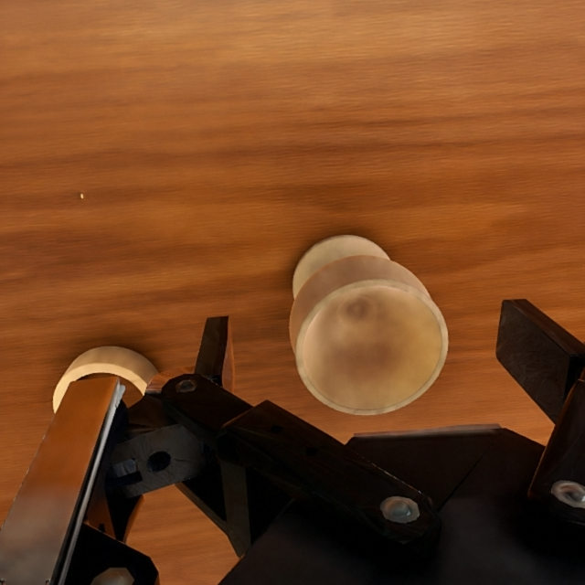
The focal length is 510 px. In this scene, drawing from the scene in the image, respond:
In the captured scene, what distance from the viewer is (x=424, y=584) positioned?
70 millimetres

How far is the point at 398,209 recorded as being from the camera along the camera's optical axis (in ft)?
0.65

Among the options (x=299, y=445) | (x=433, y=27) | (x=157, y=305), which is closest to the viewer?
(x=299, y=445)

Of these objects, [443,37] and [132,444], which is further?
[443,37]

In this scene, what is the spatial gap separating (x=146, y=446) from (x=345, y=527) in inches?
2.01

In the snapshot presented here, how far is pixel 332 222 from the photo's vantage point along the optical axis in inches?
7.75

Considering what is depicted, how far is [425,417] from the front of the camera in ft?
0.77

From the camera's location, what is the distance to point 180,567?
259 mm

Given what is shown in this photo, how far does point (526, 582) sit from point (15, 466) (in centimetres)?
22.9

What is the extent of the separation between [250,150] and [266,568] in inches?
5.68

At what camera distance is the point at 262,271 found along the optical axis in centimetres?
20.3

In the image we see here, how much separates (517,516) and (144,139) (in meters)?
0.16

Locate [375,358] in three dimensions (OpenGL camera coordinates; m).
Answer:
(0.028, -0.023, -0.175)

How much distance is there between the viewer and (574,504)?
0.240ft

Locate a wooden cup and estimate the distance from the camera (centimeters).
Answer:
(365, 357), 17.6 centimeters

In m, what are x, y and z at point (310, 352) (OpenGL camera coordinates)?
(0.006, -0.019, -0.160)

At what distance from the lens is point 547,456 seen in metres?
0.08

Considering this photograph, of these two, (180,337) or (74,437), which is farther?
(180,337)
